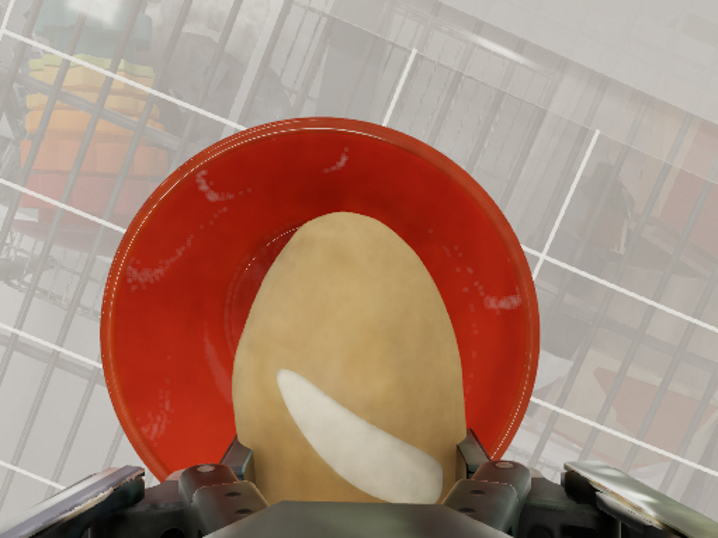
Seen from the camera, of the spot at x=269, y=264 and the spot at x=530, y=524 the further one is the spot at x=269, y=264.
The spot at x=269, y=264 and the spot at x=364, y=472 sit about 145 mm from each other.
As the crow flies, the spot at x=530, y=524 to the spot at x=405, y=440 is 35 mm.
The spot at x=405, y=440 has a depth from the camera of 167 mm.
The spot at x=434, y=170 has a depth from the camera of 241 mm.
Looking through the camera, the spot at x=367, y=476 is about 165 mm away.
Seen from the camera, the spot at x=364, y=472 lies at a depth of 165 mm.
